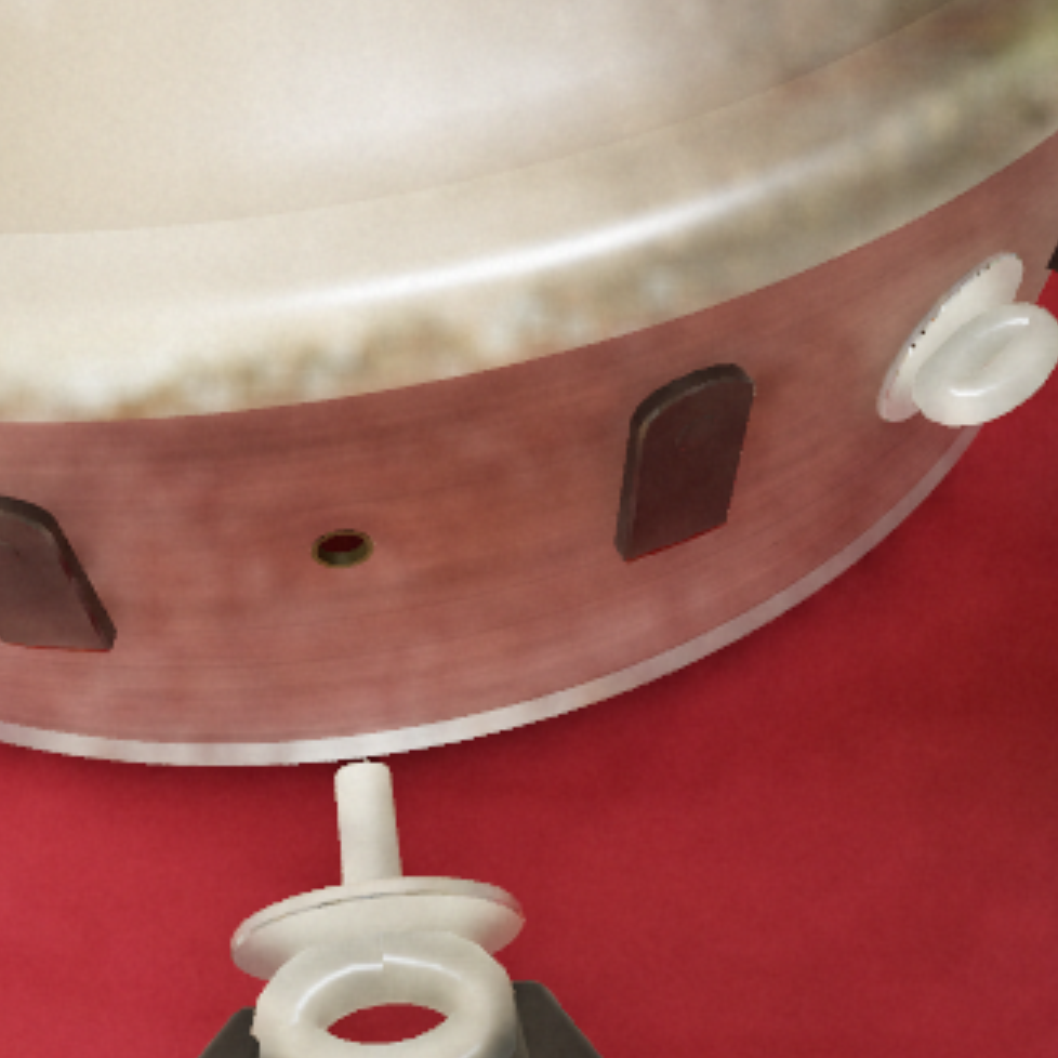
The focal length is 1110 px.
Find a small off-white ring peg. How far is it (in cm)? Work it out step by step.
Position in the image: (430, 959)
Opposite edges: (282, 902), (515, 1051)
Size in pixels = √((515 − 282)² + (1051 − 902)²) = 277 px
Physical size ≈ 2.4 cm
Distance from the camera = focal length × physical size ÷ size in pixels = 1110 × 2.4 ÷ 277 = 9.6 cm
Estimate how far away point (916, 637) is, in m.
0.186
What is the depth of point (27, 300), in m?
0.114
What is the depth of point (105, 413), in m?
0.115
